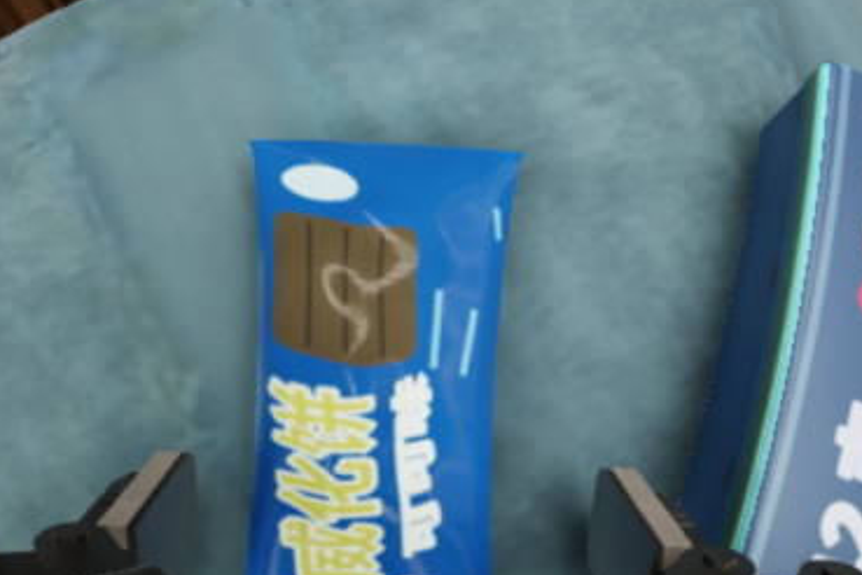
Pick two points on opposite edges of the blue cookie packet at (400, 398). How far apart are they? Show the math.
Real span ≈ 4.7 cm
Edge pixels: (257, 394), (492, 401)
Span in the image = √((492 − 257)² + (401 − 394)²) = 235 px
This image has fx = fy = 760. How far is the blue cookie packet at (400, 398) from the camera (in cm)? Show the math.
Depth = focal length × real span / span in the image = 760 × 4.7 / 235 = 15.2 cm
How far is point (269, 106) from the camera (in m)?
0.186
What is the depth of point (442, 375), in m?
0.147
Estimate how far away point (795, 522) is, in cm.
13.0
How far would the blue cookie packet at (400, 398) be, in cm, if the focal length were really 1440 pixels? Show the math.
Depth = focal length × real span / span in the image = 1440 × 4.7 / 235 = 28.8 cm
